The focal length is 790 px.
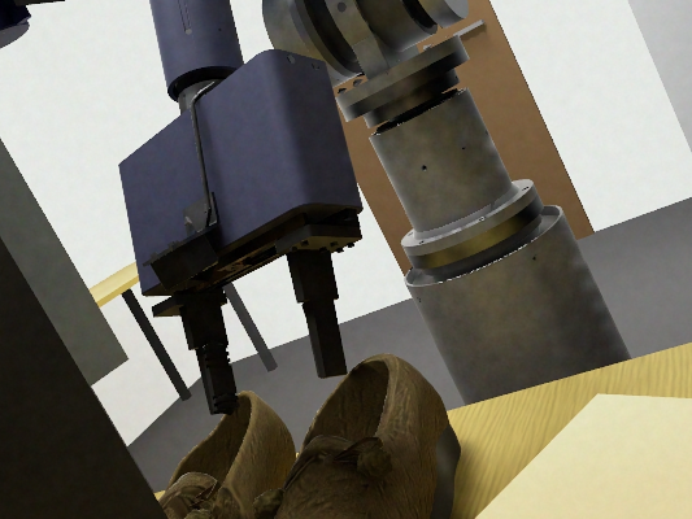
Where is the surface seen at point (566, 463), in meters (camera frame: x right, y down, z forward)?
(0.072, 0.066, 0.259)

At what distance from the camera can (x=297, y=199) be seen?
0.373m

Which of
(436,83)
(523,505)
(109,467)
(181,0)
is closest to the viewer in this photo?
(523,505)

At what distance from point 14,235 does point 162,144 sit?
1.015 ft

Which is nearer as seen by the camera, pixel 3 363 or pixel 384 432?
pixel 3 363

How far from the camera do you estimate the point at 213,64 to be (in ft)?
1.429

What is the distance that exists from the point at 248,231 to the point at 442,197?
33.4cm

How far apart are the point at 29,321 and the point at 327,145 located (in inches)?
6.43

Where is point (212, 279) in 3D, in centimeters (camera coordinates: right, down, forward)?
(-7.5, 1.1, 44.6)

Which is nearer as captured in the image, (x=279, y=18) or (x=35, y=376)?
(x=35, y=376)

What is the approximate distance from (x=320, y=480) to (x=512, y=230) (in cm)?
32.2

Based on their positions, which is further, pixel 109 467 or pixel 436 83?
pixel 436 83

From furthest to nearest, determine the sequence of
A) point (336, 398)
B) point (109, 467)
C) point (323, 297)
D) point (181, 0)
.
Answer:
1. point (336, 398)
2. point (181, 0)
3. point (323, 297)
4. point (109, 467)

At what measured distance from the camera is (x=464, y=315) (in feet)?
2.294

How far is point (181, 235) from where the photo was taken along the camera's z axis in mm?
434

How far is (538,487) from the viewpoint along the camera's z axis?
0.835ft

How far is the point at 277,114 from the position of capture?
0.383 m

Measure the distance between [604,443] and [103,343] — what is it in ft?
1.837

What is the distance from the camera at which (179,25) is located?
1.447 feet

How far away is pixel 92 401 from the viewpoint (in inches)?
12.95

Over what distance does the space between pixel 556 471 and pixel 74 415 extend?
0.187 meters

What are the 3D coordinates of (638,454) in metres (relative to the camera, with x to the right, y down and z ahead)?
(0.090, 0.060, 0.245)

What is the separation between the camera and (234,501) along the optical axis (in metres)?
0.529
